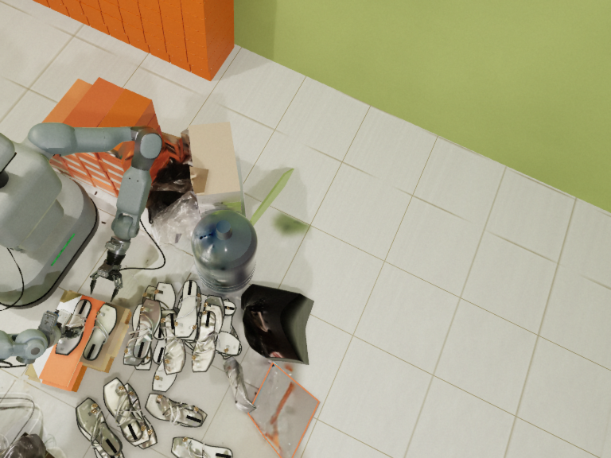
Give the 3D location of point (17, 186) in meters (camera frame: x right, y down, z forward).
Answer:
(-0.909, -0.134, 1.711)

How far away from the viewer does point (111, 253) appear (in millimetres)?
2092

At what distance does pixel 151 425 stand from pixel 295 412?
0.594 metres

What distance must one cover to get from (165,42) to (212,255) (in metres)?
1.286

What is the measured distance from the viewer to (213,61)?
9.236ft

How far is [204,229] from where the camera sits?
215.1 centimetres

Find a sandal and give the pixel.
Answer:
(184, 319)

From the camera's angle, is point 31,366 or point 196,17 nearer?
point 31,366

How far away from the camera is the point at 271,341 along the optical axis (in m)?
2.317

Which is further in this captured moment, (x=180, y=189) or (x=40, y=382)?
(x=180, y=189)

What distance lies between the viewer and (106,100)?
7.080ft

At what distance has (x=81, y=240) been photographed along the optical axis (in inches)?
93.00

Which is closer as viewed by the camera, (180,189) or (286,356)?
(286,356)

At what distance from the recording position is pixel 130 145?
7.104 feet

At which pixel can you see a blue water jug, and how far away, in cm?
[214,248], 211.9 cm

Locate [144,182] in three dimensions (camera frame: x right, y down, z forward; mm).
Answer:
(-604, -175, 2035)

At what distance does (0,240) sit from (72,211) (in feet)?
1.709

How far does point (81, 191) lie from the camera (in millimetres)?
2322

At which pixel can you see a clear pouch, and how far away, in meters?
(274,401), 2.313 meters

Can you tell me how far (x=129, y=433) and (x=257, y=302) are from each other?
0.720 meters

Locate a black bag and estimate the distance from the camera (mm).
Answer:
[264,308], 2312 mm
